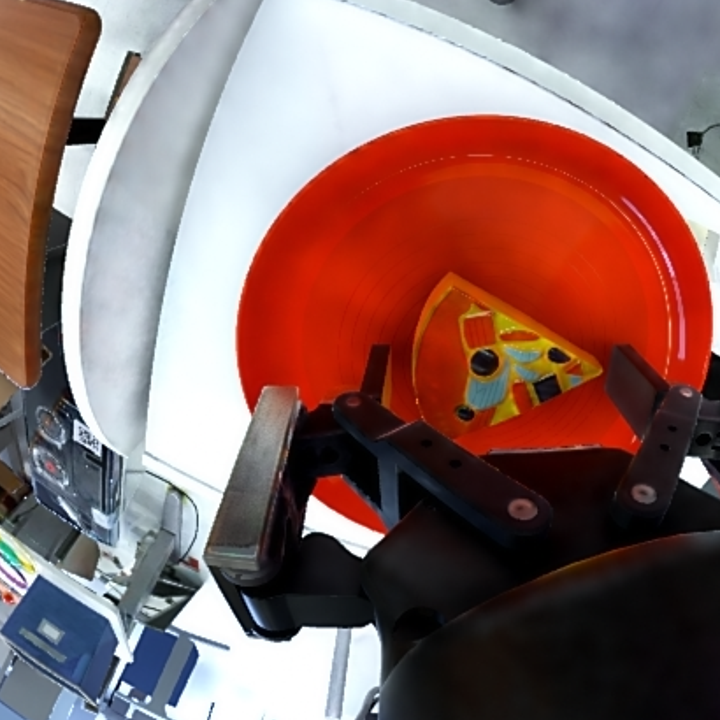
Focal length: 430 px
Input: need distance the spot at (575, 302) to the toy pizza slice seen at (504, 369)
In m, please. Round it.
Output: Approx. 0.04 m.
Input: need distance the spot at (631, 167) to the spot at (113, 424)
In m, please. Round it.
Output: Approx. 0.24 m.
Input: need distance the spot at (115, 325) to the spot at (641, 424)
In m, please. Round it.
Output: Approx. 0.20 m.
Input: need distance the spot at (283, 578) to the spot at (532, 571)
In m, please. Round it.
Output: Approx. 0.05 m.
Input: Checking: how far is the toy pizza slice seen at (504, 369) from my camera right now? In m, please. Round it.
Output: Approx. 0.14 m.
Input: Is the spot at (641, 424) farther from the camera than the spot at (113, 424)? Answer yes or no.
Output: No.
